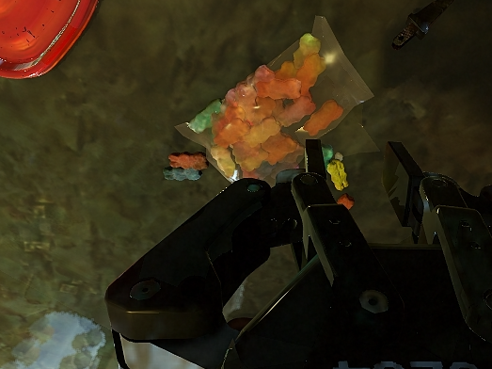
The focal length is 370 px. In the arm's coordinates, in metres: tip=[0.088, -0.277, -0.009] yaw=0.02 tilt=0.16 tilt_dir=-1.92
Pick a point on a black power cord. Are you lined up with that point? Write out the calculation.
Black power cord: at (419, 24)
Where the gripper would land: (339, 88)
Error right in the picture ≈ 0.044 m
Error up in the picture ≈ 0.043 m
Picture right, in the arm's axes = (cos(yaw), sin(yaw)) = (cos(0.02), sin(0.02)) = (1.000, 0.020)
Picture up, in the arm's axes = (-sin(yaw), cos(yaw)) = (-0.020, 1.000)
Move = error right * picture right + error up * picture up = 0.044 * (1.000, 0.020) + 0.043 * (-0.020, 1.000) = (0.043, 0.044) m
New position = tip + move = (0.088, -0.277) + (0.043, 0.044) = (0.131, -0.233) m
Distance to move = sqrt(0.043^2 + 0.044^2) = 0.062 m
Lined up (within 0.02 m)? 0.062 >= 0.02, so no
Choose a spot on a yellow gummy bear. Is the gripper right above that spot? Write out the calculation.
Yellow gummy bear: at (337, 167)
Where the gripper would land: (339, 88)
Error right in the picture ≈ 0.006 m
Error up in the picture ≈ -0.072 m
Picture right, in the arm's axes = (cos(yaw), sin(yaw)) = (cos(0.02), sin(0.02)) = (1.000, 0.020)
Picture up, in the arm's axes = (-sin(yaw), cos(yaw)) = (-0.020, 1.000)
Move = error right * picture right + error up * picture up = 0.006 * (1.000, 0.020) + (-0.072) * (-0.020, 1.000) = (0.007, -0.072) m
New position = tip + move = (0.088, -0.277) + (0.007, -0.072) = (0.095, -0.349) m
Distance to move = sqrt(0.007^2 + (-0.072)^2) = 0.072 m
Lined up (within 0.02 m)? 0.072 >= 0.02, so no
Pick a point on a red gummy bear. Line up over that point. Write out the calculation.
Red gummy bear: at (182, 161)
Where the gripper would land: (339, 88)
Error right in the picture ≈ -0.119 m
Error up in the picture ≈ -0.076 m
Picture right, in the arm's axes = (cos(yaw), sin(yaw)) = (cos(0.02), sin(0.02)) = (1.000, 0.020)
Picture up, in the arm's axes = (-sin(yaw), cos(yaw)) = (-0.020, 1.000)
Move = error right * picture right + error up * picture up = -0.119 * (1.000, 0.020) + (-0.076) * (-0.020, 1.000) = (-0.117, -0.078) m
New position = tip + move = (0.088, -0.277) + (-0.117, -0.078) = (-0.029, -0.355) m
Distance to move = sqrt((-0.117)^2 + (-0.078)^2) = 0.141 m
Already lined up (within 0.02 m)? 0.141 >= 0.02, so no
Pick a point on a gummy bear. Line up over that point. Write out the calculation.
Gummy bear: at (190, 174)
Where the gripper would land: (339, 88)
Error right in the picture ≈ -0.114 m
Error up in the picture ≈ -0.088 m
Picture right, in the arm's axes = (cos(yaw), sin(yaw)) = (cos(0.02), sin(0.02)) = (1.000, 0.020)
Picture up, in the arm's axes = (-sin(yaw), cos(yaw)) = (-0.020, 1.000)
Move = error right * picture right + error up * picture up = -0.114 * (1.000, 0.020) + (-0.088) * (-0.020, 1.000) = (-0.112, -0.090) m
New position = tip + move = (0.088, -0.277) + (-0.112, -0.090) = (-0.024, -0.367) m
Distance to move = sqrt((-0.112)^2 + (-0.090)^2) = 0.144 m
Already lined up (within 0.02 m)? 0.144 >= 0.02, so no
